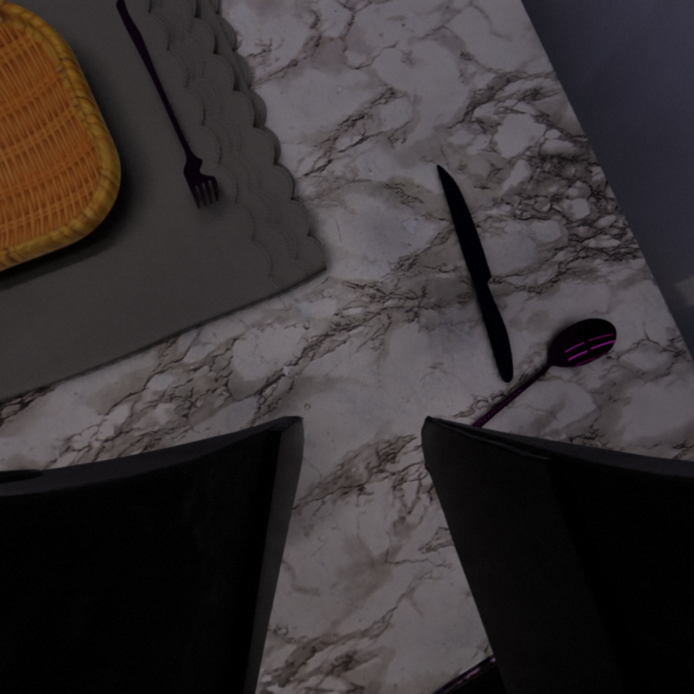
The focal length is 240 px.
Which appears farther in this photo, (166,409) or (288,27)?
(288,27)

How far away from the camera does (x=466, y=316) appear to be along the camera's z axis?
23.1cm

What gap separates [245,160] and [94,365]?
0.213 meters

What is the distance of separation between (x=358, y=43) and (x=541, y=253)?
0.274 metres

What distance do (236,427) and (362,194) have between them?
0.241 m

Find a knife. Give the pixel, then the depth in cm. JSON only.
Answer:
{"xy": [498, 339], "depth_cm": 22.8}

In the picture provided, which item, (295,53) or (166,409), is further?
(295,53)

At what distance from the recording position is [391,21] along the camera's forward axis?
0.792 feet

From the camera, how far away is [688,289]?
0.270 m

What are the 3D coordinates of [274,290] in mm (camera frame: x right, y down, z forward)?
(-62, -49, 209)

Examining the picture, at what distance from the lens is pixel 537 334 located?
9.28 inches

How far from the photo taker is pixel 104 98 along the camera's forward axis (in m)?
0.212

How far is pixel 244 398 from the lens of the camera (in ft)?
0.694

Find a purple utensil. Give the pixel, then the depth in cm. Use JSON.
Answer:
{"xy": [580, 348], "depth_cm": 23.1}

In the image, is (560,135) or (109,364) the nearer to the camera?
(109,364)

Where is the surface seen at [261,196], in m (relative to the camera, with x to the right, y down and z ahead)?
(-0.075, -0.132, 0.213)

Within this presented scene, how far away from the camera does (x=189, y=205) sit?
0.212 m

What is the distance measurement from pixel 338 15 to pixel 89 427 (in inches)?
17.44

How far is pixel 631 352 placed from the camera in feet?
0.796

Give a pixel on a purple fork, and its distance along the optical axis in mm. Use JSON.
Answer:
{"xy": [195, 166], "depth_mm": 213}
